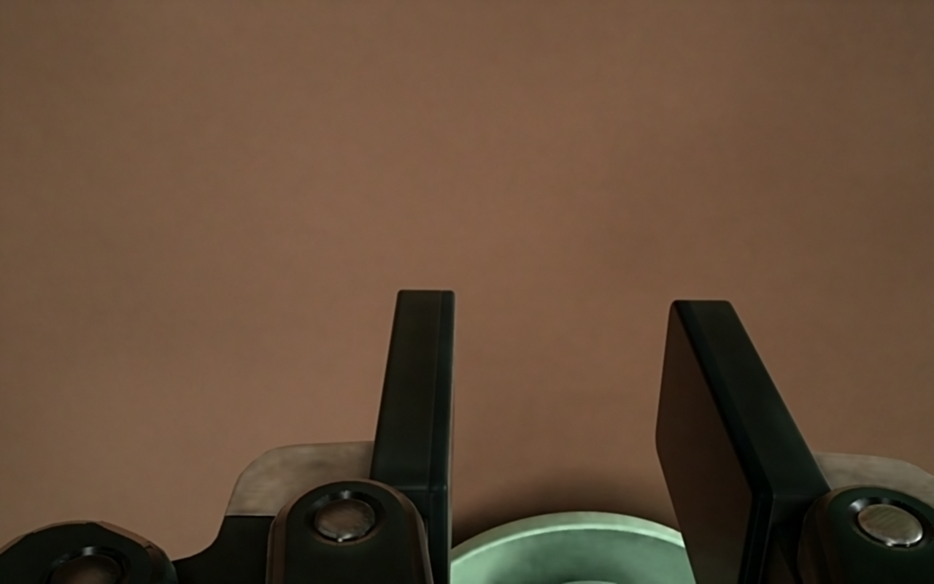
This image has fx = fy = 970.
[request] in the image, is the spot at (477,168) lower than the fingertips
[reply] no
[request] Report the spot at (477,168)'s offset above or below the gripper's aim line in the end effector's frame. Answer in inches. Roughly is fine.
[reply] down 2 in
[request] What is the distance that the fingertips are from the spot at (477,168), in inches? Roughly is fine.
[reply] ~9 in
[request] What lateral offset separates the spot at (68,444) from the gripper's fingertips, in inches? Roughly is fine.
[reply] left 7 in
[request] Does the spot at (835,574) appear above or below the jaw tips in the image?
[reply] below
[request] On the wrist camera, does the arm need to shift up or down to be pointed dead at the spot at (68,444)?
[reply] down
